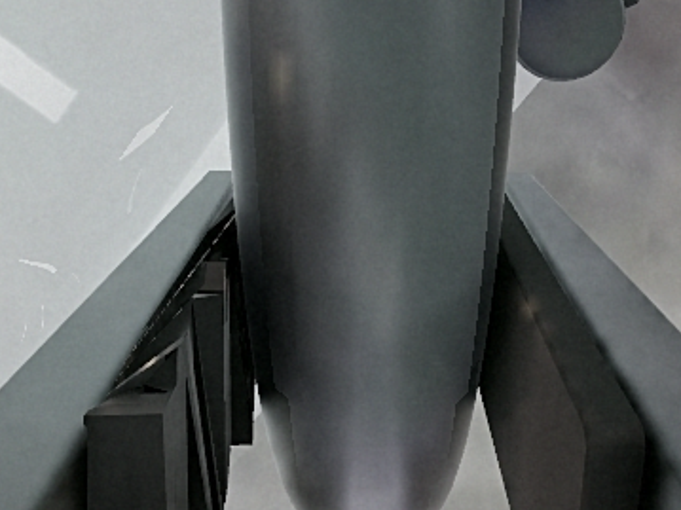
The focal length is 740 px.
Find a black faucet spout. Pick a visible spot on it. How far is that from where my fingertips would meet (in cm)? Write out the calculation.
Where the fingertips would meet: at (367, 256), depth ≈ 8.7 cm
Black faucet spout: at (382, 27), depth ≈ 4.7 cm
Ahead = object depth - fingertip depth = 4.7 - 8.7 = -4.0 cm
Right of the fingertips ≈ 0.0 cm
Down from the fingertips ≈ -1.8 cm
Distance = √(ahead² + right² + down²) = √((-4.0)² + 0.0² + (-1.8)²) = 4.4 cm
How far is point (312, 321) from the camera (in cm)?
5.8
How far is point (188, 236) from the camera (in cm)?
6.4
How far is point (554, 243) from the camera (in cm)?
6.3
